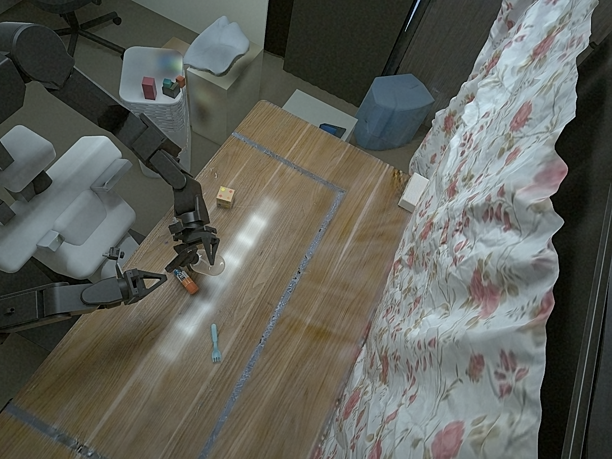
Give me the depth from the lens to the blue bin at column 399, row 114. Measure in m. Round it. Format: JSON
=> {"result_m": 2.4}
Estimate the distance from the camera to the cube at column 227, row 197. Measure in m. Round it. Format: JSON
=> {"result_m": 1.3}
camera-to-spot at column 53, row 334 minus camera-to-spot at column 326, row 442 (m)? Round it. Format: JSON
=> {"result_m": 0.6}
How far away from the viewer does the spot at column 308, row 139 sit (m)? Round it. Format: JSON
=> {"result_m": 1.6}
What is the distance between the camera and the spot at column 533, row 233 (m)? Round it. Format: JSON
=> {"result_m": 0.5}
